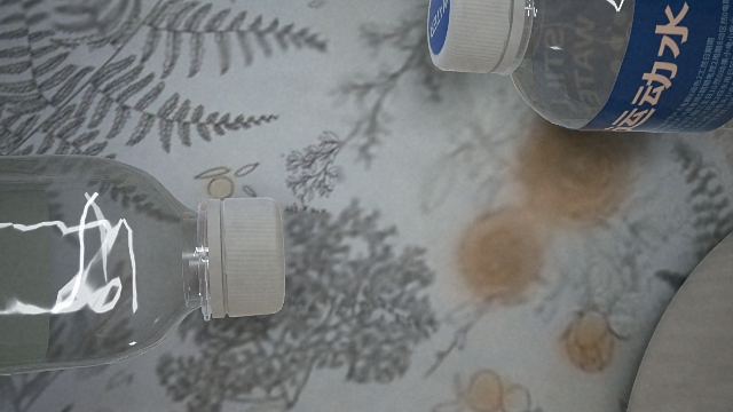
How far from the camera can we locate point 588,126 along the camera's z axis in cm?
19.3

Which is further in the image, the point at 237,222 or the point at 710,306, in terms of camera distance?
the point at 710,306

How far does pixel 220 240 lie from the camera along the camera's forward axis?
0.161m

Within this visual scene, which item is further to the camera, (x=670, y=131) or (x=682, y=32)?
(x=670, y=131)

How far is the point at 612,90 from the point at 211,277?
0.114 meters

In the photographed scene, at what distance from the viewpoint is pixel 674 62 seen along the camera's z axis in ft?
0.578

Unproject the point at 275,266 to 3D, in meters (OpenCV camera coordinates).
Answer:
(-0.022, 0.014, 0.163)

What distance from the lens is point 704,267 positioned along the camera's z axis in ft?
0.704

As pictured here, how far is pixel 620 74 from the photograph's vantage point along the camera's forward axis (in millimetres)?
176

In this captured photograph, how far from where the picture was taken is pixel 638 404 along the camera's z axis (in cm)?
20.4

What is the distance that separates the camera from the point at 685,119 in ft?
0.634

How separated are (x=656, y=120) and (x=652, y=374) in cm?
7.5

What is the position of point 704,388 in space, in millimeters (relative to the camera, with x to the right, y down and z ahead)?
(88, 48, 176)

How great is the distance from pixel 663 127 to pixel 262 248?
0.400 ft

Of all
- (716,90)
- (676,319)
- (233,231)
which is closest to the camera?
(233,231)

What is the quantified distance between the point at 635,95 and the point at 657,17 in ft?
0.068

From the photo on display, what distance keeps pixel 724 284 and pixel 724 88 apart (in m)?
0.057

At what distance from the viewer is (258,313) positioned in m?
0.172

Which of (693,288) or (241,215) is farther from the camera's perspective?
(693,288)

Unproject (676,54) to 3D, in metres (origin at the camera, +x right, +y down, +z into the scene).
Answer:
(0.080, -0.039, 0.175)

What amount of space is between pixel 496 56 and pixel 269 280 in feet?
0.284

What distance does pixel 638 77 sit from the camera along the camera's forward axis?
0.177m

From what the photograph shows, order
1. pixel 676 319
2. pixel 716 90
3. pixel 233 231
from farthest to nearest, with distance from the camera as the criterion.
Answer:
pixel 676 319 > pixel 716 90 > pixel 233 231
